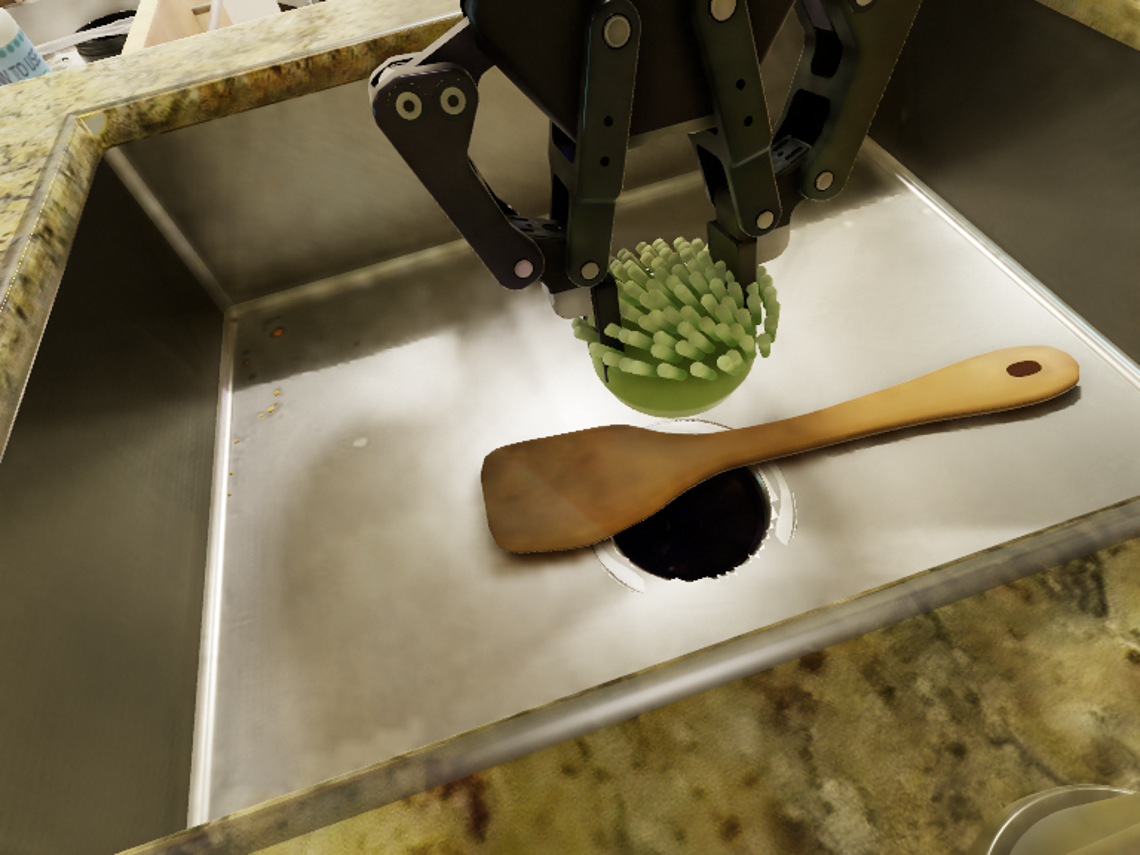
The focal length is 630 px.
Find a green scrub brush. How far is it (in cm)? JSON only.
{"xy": [711, 330], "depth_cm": 18.7}
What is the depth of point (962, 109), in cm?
40.8
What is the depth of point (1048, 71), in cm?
34.5
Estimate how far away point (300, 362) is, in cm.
44.7
